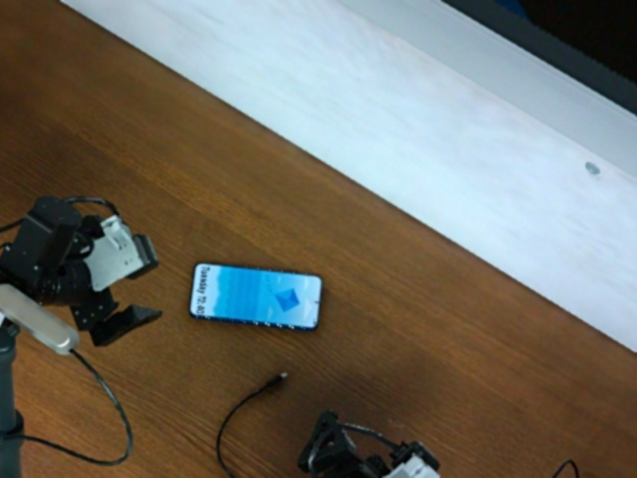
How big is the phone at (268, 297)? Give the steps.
Physical span ~ 15.8 cm
Opposite edges: (191, 289), (321, 304)
Span in the image = sqrt((321 - 191)**2 + (304 - 289)**2) = 131 px
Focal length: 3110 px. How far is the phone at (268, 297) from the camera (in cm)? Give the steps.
Distance = focal length * physical span / span in the image = 3110 * 15.8 / 131 = 375.1 cm
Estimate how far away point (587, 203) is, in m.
3.549
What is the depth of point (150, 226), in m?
3.805
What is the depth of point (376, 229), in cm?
381.3
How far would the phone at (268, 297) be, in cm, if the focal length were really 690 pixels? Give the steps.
Distance = focal length * physical span / span in the image = 690 * 15.8 / 131 = 83.2 cm
